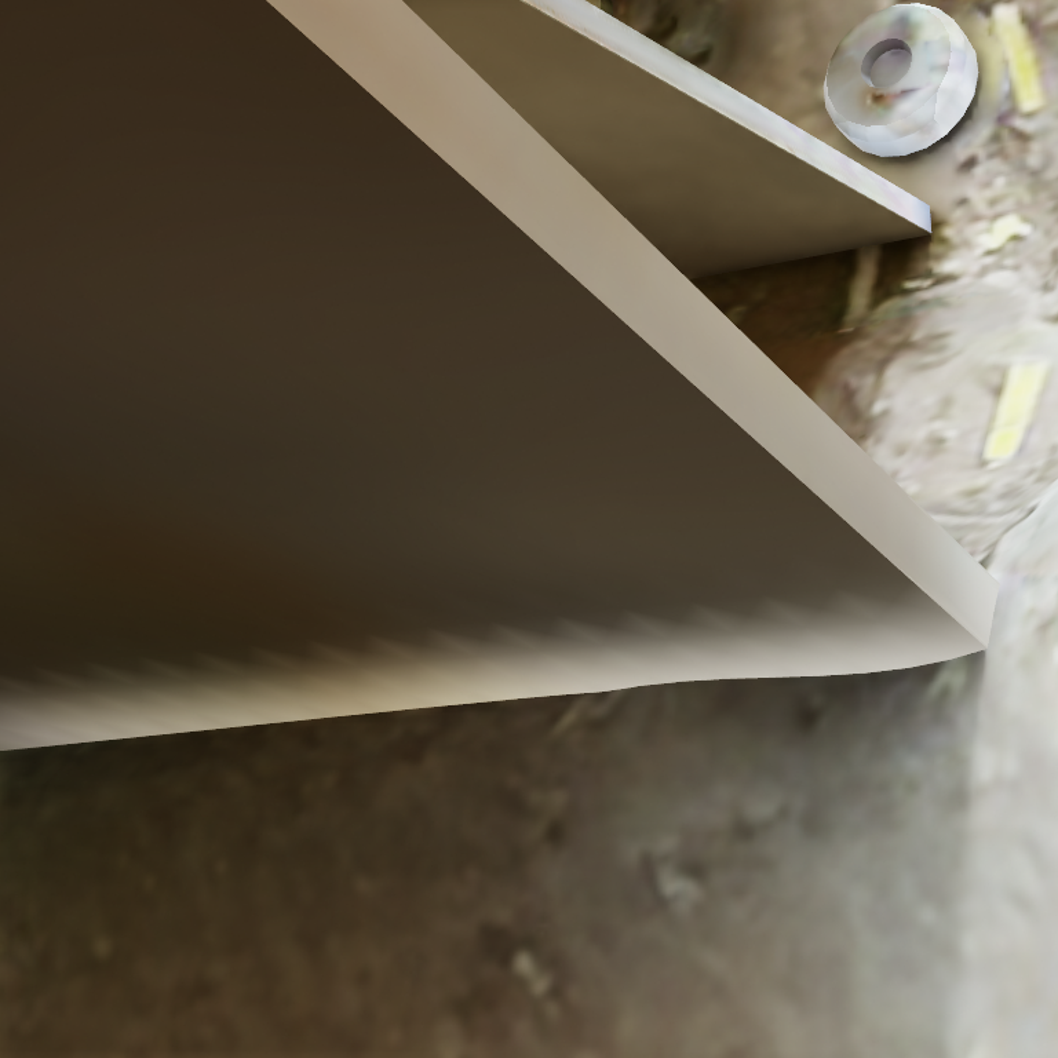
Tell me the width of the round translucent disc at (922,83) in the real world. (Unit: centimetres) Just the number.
8
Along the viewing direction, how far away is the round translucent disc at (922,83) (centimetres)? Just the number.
121
